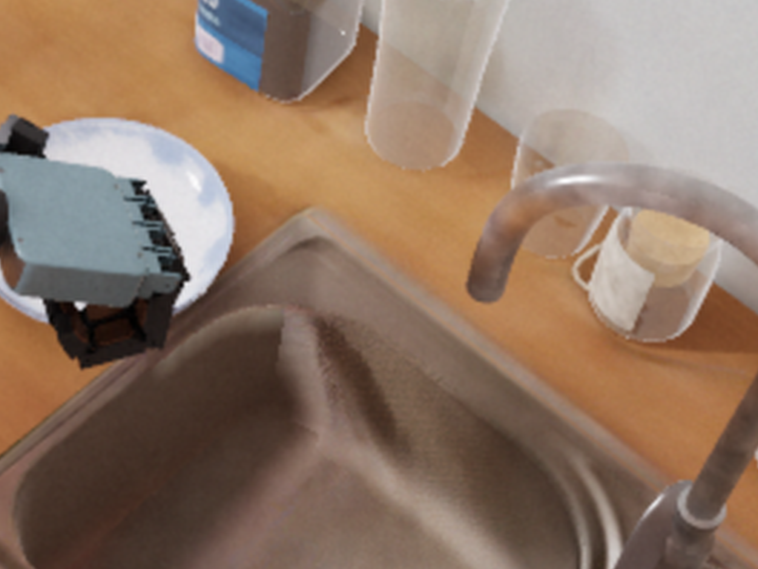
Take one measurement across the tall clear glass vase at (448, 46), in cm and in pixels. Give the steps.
Physical size ≈ 8.8 cm
Edge pixels: (379, 38), (490, 51)
Size in pixels = sqrt((490 - 379)^2 + (51 - 38)^2) = 112 px
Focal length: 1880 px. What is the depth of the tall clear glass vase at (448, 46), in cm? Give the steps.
Depth = focal length * physical size / size in pixels = 1880 * 8.8 / 112 = 147.7 cm
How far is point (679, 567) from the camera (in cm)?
133.6
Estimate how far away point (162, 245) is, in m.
1.243
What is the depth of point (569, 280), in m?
1.537
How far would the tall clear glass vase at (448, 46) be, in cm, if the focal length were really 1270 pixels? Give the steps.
Depth = focal length * physical size / size in pixels = 1270 * 8.8 / 112 = 99.8 cm
